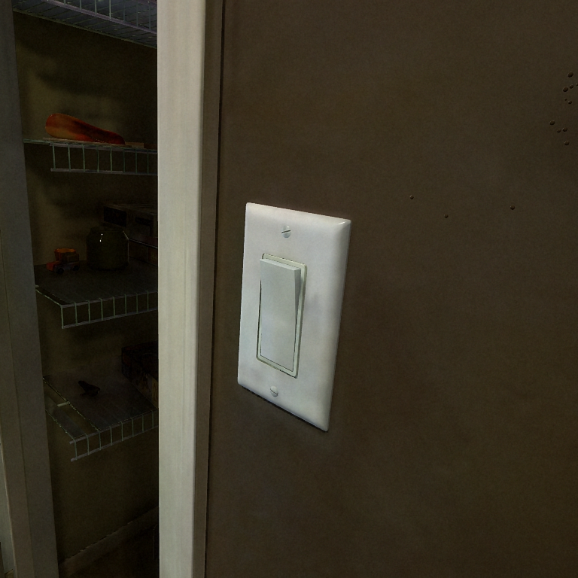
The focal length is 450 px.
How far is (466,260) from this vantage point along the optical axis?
0.616ft

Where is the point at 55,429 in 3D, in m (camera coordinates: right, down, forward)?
(-0.624, 0.375, 1.205)

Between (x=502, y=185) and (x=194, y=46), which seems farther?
(x=194, y=46)

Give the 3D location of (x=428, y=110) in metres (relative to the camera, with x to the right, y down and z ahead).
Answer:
(0.058, -0.075, 0.189)

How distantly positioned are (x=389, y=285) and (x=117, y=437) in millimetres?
1354

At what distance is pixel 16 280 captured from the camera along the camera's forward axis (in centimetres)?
83.0

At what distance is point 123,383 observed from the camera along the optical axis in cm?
114.5

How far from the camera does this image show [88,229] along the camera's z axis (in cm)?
114.2

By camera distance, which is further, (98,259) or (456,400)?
(98,259)

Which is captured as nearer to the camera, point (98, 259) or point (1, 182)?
point (1, 182)

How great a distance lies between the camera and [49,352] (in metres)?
1.14

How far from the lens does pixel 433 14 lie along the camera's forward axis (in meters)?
0.18

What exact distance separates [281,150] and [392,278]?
9.3 centimetres

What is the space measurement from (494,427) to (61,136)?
0.90m

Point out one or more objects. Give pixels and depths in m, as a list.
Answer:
- box (114, 211): 1.077 m
- light switch rocker (285, 276): 0.243 m
- toy lorry (62, 266): 1.009 m

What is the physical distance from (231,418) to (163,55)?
0.24 meters

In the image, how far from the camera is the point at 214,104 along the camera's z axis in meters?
0.27

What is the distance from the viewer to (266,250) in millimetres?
257
